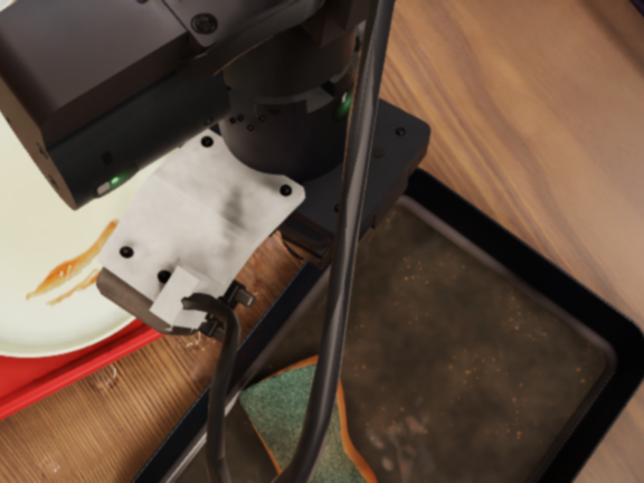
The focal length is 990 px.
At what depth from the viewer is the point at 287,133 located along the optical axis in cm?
36.5

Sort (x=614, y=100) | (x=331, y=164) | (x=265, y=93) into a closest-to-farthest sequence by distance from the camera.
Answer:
(x=265, y=93) < (x=331, y=164) < (x=614, y=100)

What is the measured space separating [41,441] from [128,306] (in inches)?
8.54

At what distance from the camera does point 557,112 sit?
0.608m

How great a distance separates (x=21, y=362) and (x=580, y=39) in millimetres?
393

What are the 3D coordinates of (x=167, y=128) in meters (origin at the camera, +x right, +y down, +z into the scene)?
(-0.048, -0.035, 0.307)

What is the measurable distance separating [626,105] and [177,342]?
0.310 meters

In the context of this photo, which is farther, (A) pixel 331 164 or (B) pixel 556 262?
(B) pixel 556 262

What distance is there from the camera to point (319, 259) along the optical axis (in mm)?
413

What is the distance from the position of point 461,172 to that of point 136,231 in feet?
0.873

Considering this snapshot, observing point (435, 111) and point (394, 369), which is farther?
point (435, 111)

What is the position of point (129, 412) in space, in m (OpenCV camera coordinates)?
(-0.112, 0.099, 0.574)

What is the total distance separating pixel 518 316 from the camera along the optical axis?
57.2cm

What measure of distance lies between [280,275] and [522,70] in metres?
0.198

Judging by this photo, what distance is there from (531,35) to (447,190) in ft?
0.446

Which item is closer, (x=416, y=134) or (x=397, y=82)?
(x=416, y=134)

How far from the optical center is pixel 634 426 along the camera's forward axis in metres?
0.565

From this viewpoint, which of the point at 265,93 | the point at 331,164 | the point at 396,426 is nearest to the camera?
the point at 265,93

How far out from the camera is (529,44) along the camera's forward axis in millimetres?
619

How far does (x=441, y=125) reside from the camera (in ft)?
1.995

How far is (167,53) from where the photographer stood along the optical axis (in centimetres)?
28.6

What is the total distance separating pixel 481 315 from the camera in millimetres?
573

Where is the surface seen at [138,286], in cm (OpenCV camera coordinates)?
(-7.2, 1.8, 38.8)
